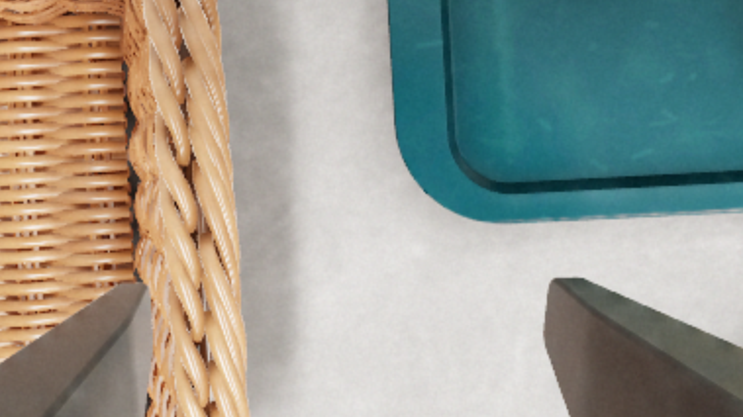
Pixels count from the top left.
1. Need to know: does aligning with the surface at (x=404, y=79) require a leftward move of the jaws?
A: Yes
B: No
B
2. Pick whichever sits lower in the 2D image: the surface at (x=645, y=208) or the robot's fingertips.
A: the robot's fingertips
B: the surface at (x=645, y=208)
A
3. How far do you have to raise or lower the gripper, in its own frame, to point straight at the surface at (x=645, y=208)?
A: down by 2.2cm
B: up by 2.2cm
A
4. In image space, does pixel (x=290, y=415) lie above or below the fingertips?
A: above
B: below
B
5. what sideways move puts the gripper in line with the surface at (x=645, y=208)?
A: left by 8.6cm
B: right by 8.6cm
B
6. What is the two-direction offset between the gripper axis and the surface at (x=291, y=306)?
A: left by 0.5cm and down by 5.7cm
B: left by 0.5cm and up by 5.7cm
A
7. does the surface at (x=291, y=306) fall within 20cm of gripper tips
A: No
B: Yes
B
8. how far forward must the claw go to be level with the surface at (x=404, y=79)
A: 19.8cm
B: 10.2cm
B
